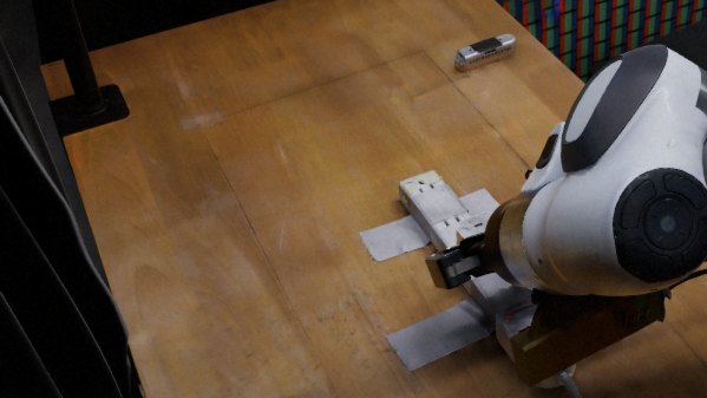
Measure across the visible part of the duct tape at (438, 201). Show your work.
Physical size ≈ 14.8 cm
Edges: (365, 246), (483, 188)
Size in pixels = √((483 − 365)² + (246 − 188)²) = 131 px
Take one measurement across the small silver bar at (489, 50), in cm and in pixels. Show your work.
Physical size ≈ 8.5 cm
Edges: (454, 63), (515, 41)
Size in pixels = √((515 − 454)² + (63 − 41)²) = 65 px
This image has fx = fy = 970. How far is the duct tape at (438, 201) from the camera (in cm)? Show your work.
Distance from the camera = focal length × physical size ÷ size in pixels = 970 × 14.8 ÷ 131 = 109.6 cm
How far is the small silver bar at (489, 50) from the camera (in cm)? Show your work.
Distance from the camera = focal length × physical size ÷ size in pixels = 970 × 8.5 ÷ 65 = 126.8 cm
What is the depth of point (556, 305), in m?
0.748
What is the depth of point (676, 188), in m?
0.590
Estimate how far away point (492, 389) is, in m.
0.855
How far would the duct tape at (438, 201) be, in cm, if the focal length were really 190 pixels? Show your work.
Distance from the camera = focal length × physical size ÷ size in pixels = 190 × 14.8 ÷ 131 = 21.5 cm
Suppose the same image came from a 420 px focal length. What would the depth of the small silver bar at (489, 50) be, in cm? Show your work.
Distance from the camera = focal length × physical size ÷ size in pixels = 420 × 8.5 ÷ 65 = 54.9 cm
